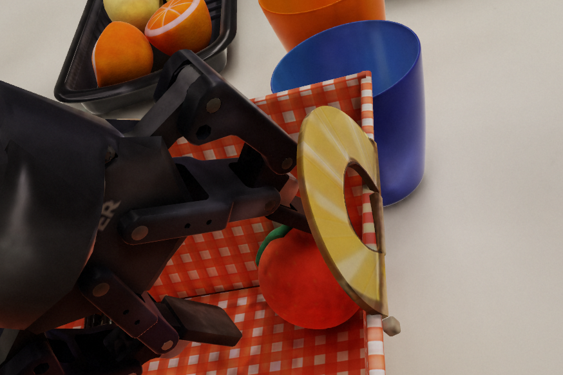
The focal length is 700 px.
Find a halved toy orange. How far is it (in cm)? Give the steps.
Position in the image: (187, 31)
Edges: (150, 42), (209, 13)
Size in the image = √((209 - 150)² + (42 - 13)²) = 66 px
True size ≈ 5.3 cm
Distance = focal length × true size / size in the image = 700 × 5.3 / 66 = 56.2 cm
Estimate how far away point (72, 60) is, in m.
0.585
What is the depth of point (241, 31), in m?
0.593
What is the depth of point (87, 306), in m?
0.253
